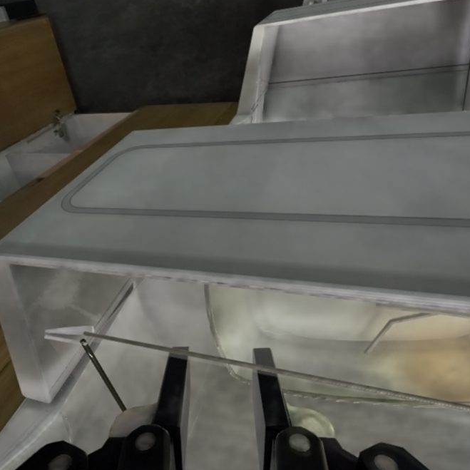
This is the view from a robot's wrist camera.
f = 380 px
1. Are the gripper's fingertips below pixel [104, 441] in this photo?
No.
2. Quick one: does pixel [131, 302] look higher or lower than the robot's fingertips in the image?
Higher.
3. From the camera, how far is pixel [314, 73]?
44 cm.
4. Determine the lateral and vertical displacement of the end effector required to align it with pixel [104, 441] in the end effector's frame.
6 cm left, then 8 cm down.
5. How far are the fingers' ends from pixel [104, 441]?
11 cm.
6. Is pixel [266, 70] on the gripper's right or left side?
Right.
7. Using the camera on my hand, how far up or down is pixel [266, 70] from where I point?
14 cm up.
